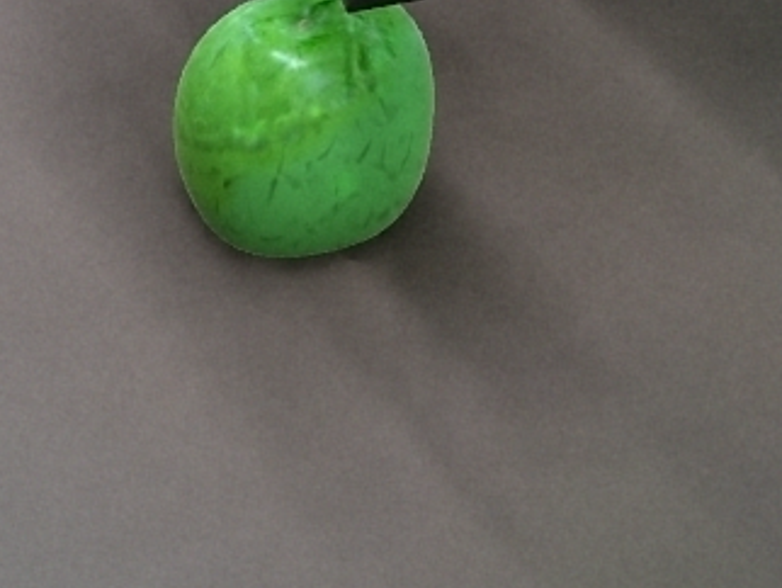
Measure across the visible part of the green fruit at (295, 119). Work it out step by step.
True span ≈ 7.4 cm
Endpoints: (175, 119), (432, 119)
Span in the image = 432 − 175 = 257 px
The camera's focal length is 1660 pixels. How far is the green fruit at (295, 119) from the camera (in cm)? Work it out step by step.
Depth = focal length × true span / span in the image = 1660 × 7.4 / 257 = 47.8 cm
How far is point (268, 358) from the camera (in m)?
0.472
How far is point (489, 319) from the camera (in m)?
0.480
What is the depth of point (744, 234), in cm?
50.0
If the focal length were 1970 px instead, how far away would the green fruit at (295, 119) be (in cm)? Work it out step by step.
Depth = focal length × true span / span in the image = 1970 × 7.4 / 257 = 56.7 cm
